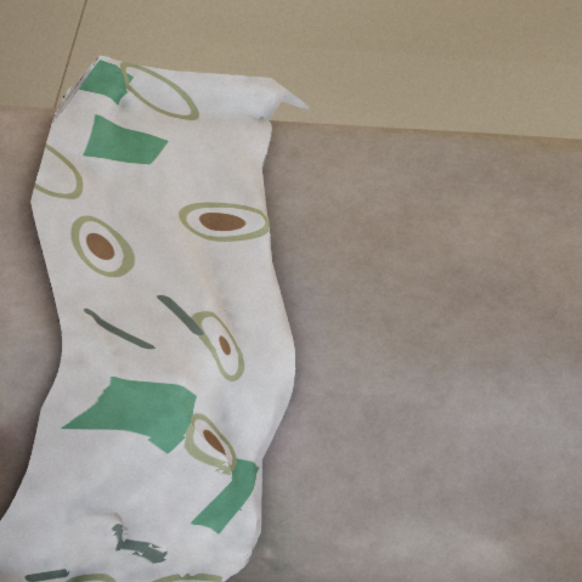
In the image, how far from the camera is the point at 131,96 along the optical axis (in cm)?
152.6

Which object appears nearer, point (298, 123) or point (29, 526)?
point (29, 526)

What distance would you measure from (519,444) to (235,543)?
5.80 inches

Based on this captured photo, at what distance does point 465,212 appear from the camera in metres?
1.477

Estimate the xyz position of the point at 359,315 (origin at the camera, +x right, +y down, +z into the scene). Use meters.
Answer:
(0.034, 0.012, 1.426)

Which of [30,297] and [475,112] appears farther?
[475,112]

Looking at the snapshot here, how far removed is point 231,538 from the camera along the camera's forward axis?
140.3 cm

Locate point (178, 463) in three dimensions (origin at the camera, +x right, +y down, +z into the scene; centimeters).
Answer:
(-5.4, 8.3, 138.0)

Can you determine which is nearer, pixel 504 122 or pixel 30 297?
pixel 30 297

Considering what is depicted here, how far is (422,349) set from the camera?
55.53 inches

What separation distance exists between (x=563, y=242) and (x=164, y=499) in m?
0.247

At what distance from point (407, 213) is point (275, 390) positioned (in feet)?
0.458

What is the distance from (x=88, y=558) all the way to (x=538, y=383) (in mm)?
238

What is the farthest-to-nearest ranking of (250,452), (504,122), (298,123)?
(504,122)
(298,123)
(250,452)

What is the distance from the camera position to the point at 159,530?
1.401m

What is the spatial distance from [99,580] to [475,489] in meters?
0.192

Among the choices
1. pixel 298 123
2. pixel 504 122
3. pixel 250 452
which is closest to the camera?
pixel 250 452

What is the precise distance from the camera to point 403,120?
2.544 meters

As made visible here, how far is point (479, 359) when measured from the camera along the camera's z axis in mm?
1407

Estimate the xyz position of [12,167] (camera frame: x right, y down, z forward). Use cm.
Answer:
(-14.6, -6.5, 150.0)

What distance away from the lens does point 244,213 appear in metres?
1.458

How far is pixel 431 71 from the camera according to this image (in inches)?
102.98

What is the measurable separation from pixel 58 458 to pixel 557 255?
0.898 feet
